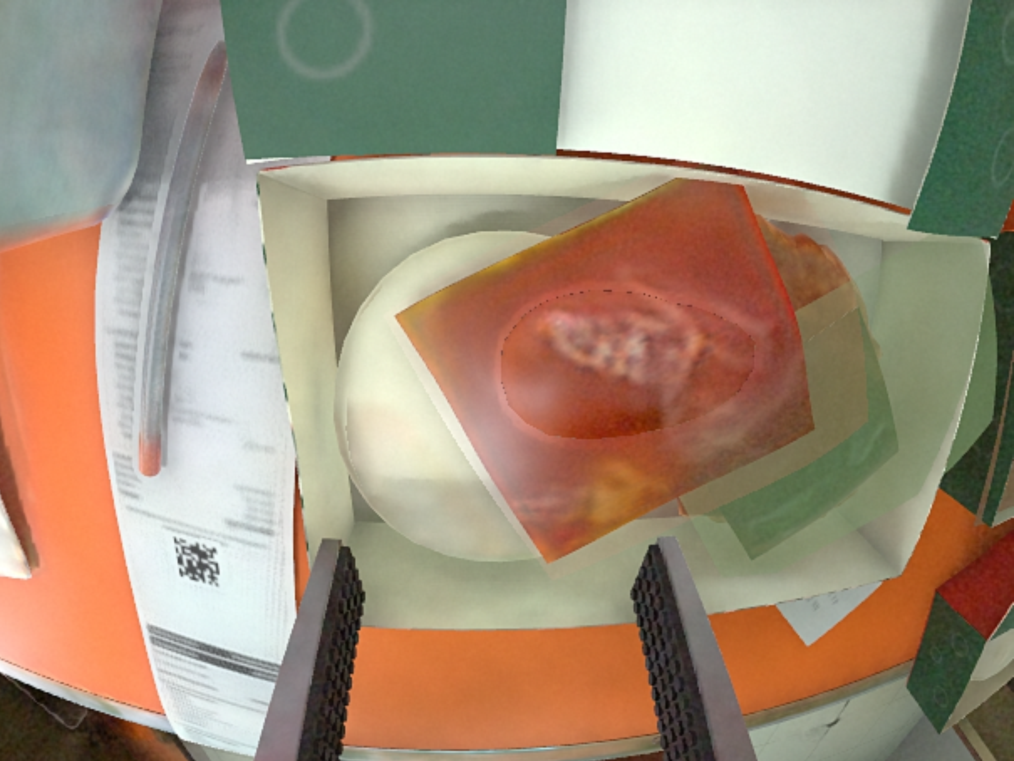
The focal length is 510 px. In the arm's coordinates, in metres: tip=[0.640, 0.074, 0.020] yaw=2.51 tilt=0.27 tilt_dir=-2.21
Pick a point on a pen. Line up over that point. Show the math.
Pen: pixel (201, 104)
Where the gripper would land: (498, 543)
Gap right in the picture ~ -0.080 m
Gap up in the picture ~ 0.116 m
Picture right, in the arm's axes = (cos(yaw), sin(yaw)) = (cos(2.51), sin(2.51)) = (-0.807, 0.590)
Picture up, in the arm's axes = (-sin(yaw), cos(yaw)) = (-0.590, -0.807)
Move = gap right * picture right + gap up * picture up = -0.080 * (-0.807, 0.590) + 0.116 * (-0.590, -0.807) = (-0.004, -0.141) m
Target = tip + move = (0.640, 0.074) + (-0.004, -0.141) = (0.636, -0.067) m
Length of the move = sqrt((-0.004)**2 + (-0.141)**2) = 0.141 m
Lined up before the move (within 0.02 m)? 0.141 >= 0.02, so no
